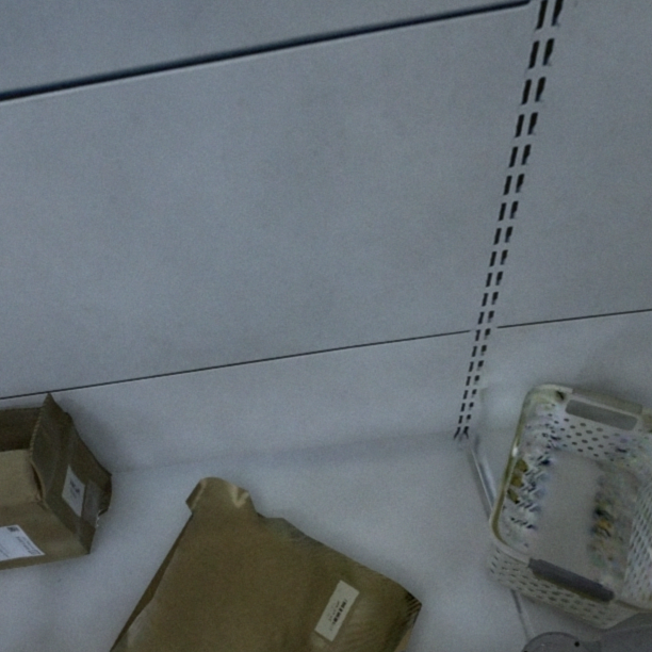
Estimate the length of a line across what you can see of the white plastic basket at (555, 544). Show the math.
Real size ~ 24.2 cm
Opposite edges: (567, 614), (625, 399)
Size in the image = sqrt((625 - 567)**2 + (614 - 399)**2) = 223 px
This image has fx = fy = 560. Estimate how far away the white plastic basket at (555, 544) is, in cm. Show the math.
Distance = focal length * real size / size in the image = 560 * 24.2 / 223 = 60.8 cm
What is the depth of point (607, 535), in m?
0.625
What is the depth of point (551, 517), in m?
0.644
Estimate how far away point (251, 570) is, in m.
0.630
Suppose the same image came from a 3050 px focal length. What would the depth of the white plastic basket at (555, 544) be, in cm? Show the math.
Distance = focal length * real size / size in the image = 3050 * 24.2 / 223 = 331.0 cm
